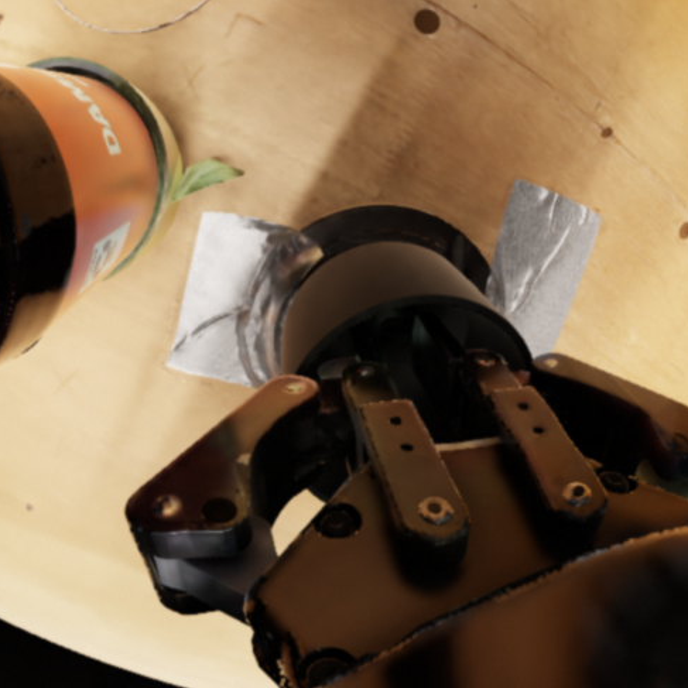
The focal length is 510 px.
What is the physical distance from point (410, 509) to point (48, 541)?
261mm

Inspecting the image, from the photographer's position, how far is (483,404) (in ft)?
0.375

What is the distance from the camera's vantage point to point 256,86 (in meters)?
0.163

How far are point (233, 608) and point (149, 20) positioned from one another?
0.603 feet

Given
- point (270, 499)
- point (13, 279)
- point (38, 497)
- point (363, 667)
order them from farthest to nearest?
1. point (38, 497)
2. point (270, 499)
3. point (13, 279)
4. point (363, 667)

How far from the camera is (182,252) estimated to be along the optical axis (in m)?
0.186

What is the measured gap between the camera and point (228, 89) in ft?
0.532

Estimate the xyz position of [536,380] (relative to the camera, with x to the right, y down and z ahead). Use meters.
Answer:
(0.051, 0.010, 0.128)

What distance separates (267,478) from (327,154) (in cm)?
12.1

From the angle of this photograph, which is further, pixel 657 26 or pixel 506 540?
pixel 657 26

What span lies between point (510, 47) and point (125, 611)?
0.369 meters

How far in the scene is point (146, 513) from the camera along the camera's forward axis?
81mm

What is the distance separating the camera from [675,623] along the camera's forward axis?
0.033 meters

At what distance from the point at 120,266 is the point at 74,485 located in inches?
5.36

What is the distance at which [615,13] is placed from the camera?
161 millimetres

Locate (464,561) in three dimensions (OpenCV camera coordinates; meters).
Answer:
(0.020, 0.035, 0.076)

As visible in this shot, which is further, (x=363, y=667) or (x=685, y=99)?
(x=685, y=99)

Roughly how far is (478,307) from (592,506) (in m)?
0.071

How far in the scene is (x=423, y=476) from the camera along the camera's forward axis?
85 mm

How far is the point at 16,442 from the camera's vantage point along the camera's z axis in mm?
214

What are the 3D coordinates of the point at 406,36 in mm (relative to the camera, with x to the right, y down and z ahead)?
(24, -112, 160)

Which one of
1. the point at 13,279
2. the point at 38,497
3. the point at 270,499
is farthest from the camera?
the point at 38,497

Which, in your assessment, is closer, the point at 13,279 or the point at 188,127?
the point at 13,279
